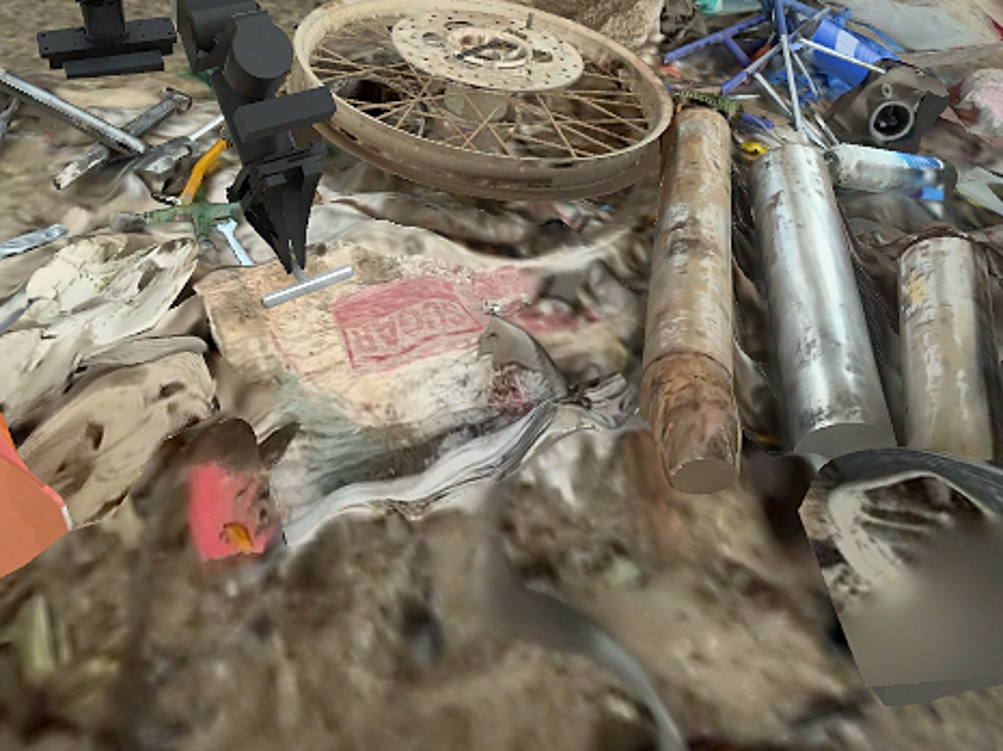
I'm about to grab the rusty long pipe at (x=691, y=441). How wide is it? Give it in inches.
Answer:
3.4 inches
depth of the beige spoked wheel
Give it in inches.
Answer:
53.6 inches
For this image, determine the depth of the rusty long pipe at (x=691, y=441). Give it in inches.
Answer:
38.0 inches
